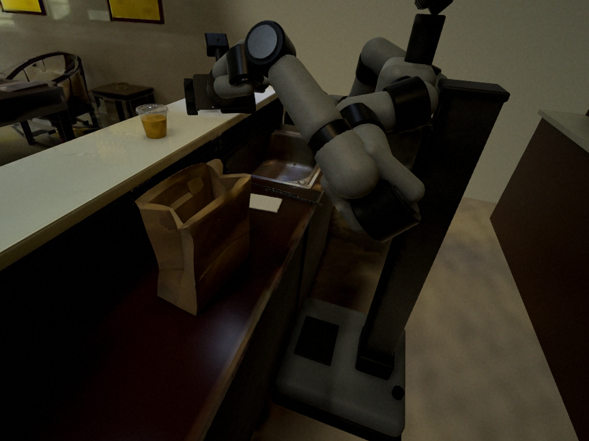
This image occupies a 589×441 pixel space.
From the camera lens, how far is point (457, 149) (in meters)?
0.747

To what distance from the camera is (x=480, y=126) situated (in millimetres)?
710

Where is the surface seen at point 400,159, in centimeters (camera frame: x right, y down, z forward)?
(25.1, -14.4, 76.0)

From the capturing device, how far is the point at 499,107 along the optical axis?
0.682 metres

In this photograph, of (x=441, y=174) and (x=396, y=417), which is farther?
(x=396, y=417)

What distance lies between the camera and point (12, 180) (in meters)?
0.627

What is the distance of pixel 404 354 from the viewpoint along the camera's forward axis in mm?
1334

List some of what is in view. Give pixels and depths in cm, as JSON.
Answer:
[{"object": "white napkin", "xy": [273, 205], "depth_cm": 105.8}, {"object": "brown paper bag", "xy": [207, 242], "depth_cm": 60.3}]

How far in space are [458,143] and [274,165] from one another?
112.9cm

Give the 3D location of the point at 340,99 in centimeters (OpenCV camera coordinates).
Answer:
(16.3, -42.8, 112.0)

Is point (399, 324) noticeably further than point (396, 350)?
No

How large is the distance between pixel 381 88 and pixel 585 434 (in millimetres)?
1562

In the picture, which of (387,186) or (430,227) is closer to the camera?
(387,186)

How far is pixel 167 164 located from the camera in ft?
2.631

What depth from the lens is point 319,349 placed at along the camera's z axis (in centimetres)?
128.8

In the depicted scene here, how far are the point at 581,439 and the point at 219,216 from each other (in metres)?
1.673

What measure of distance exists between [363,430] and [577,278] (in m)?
1.219

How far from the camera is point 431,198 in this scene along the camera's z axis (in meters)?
0.825
